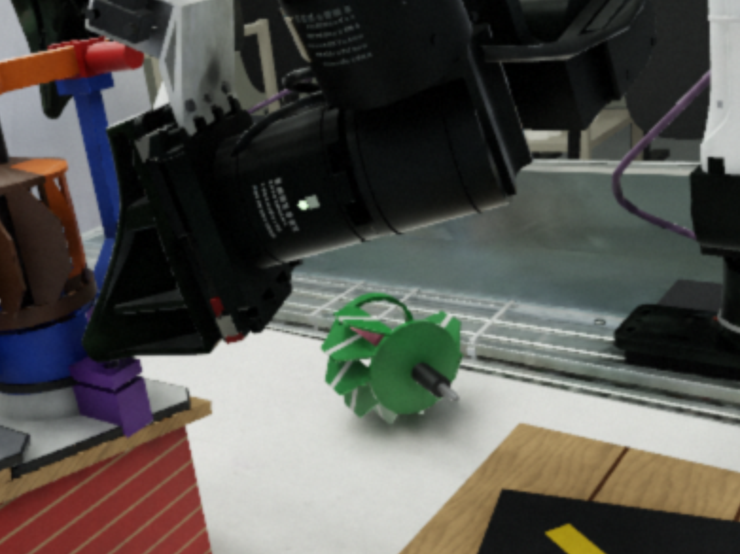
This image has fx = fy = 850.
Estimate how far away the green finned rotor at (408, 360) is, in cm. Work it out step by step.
Physical size ≈ 9.4 cm
Endpoints: (325, 353), (459, 365)
Apparent size = √((459 - 325)² + (365 - 353)²) = 135 px
Depth = focal length · physical size / apparent size = 850 · 9.4 / 135 = 59.2 cm
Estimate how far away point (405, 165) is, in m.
0.305
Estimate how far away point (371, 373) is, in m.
0.574
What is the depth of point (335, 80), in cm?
29.1
